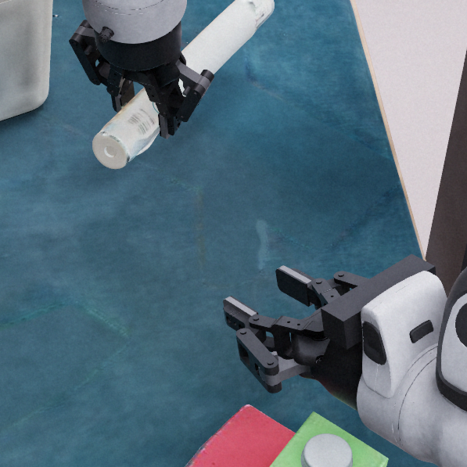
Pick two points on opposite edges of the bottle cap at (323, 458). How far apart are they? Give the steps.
True span ≈ 4.0 cm
Opposite edges: (301, 458), (352, 458)
Span in the image = 352 − 301 = 51 px
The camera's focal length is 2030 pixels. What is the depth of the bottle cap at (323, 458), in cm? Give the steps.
Distance from the camera = focal length × true span ÷ span in the image = 2030 × 4.0 ÷ 51 = 159.2 cm
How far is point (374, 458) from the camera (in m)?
1.607
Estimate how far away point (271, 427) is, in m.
1.706
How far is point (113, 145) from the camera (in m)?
1.800
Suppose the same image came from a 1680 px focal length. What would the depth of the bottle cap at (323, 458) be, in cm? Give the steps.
Distance from the camera = focal length × true span ÷ span in the image = 1680 × 4.0 ÷ 51 = 131.8 cm
